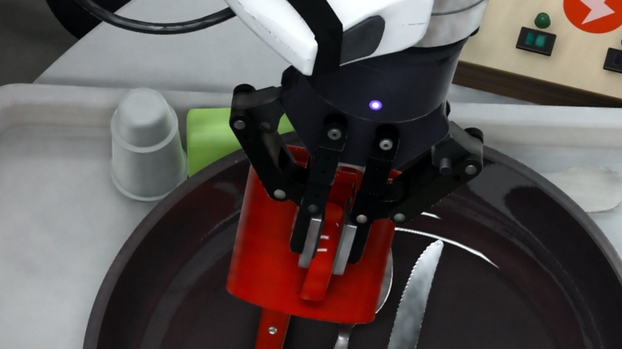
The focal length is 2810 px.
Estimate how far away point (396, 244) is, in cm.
163.1
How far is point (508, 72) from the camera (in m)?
1.670
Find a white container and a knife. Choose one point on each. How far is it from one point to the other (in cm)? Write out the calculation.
White container: at (164, 163), depth ≈ 162.0 cm
Knife: at (426, 267), depth ≈ 161.9 cm
Difference in the image plane ≈ 16.2 cm
Depth difference = 162.0 − 161.9 = 0.1 cm
Distance = √(difference in the image plane² + depth difference²) = √(16.2² + 0.1²) = 16.2 cm
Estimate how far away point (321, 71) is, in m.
1.253
